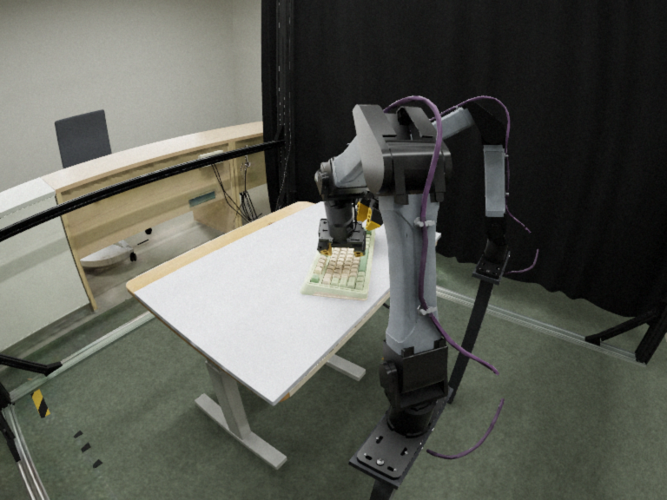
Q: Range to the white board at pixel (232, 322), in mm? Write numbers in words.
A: six hundred eighty-five millimetres
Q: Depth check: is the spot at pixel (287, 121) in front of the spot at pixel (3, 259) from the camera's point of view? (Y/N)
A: N
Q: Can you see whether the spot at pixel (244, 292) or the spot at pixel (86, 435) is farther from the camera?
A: the spot at pixel (86, 435)
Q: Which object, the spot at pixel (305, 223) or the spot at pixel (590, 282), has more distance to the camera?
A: the spot at pixel (590, 282)
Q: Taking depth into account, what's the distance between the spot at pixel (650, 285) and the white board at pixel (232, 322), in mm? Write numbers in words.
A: one thousand nine hundred sixteen millimetres
